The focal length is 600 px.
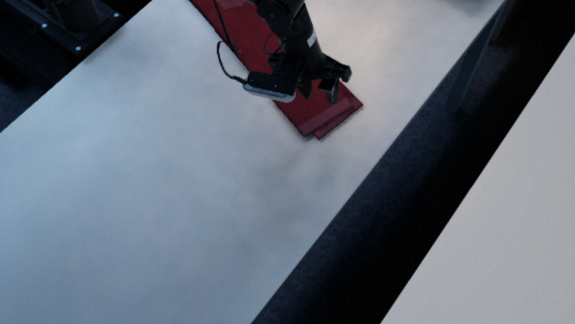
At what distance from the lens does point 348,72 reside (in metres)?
0.95

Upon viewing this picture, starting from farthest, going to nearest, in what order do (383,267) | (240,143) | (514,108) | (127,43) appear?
(514,108)
(383,267)
(127,43)
(240,143)

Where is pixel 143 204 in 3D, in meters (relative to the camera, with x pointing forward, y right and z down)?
(1.038, -0.249, 0.073)

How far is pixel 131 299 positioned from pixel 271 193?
289mm

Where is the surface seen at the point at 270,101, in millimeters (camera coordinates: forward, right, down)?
(1137, -33, -115)

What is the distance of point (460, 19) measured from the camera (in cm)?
122.8

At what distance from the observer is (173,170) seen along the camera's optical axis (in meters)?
1.07

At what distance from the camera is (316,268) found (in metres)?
1.76

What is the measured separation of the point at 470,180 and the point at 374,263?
0.43 metres

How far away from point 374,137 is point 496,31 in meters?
1.19

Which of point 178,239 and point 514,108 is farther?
point 514,108

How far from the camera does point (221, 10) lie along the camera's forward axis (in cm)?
123.1

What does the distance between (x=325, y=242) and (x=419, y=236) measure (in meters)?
0.29

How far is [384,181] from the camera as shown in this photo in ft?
6.20

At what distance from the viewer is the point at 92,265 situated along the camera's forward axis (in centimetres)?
98.7

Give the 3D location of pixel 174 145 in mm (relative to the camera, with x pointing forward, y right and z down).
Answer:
(1093, -206, -30)

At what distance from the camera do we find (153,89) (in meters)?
1.15

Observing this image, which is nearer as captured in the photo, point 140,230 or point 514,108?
point 140,230

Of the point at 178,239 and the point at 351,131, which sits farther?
the point at 351,131

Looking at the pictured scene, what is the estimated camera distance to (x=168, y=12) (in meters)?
1.24

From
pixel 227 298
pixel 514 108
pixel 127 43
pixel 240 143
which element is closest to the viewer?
pixel 227 298

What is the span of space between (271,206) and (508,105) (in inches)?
50.71

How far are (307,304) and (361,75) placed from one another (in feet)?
2.62
